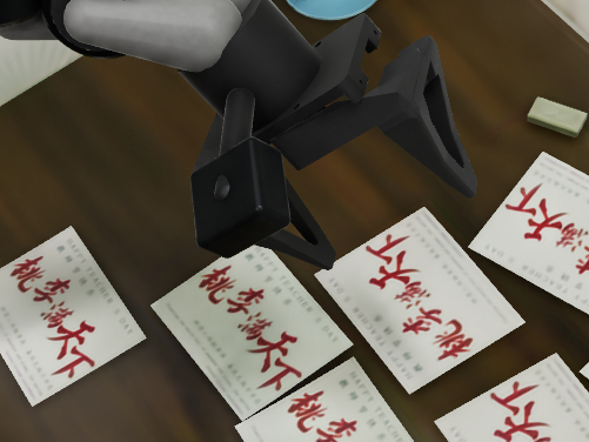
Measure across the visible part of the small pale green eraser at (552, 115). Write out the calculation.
Physical size ~ 3.6 cm
Opposite edges: (531, 108), (583, 126)
Size in the image = sqrt((583 - 531)**2 + (126 - 108)**2) = 55 px
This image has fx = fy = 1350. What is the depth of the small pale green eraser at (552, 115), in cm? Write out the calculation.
Depth = focal length * physical size / size in the image = 1350 * 3.6 / 55 = 88.4 cm
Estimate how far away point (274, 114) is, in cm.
65.8
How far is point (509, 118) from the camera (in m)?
0.941
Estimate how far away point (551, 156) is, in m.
0.918
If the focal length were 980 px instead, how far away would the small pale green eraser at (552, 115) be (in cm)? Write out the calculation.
Depth = focal length * physical size / size in the image = 980 * 3.6 / 55 = 64.1 cm
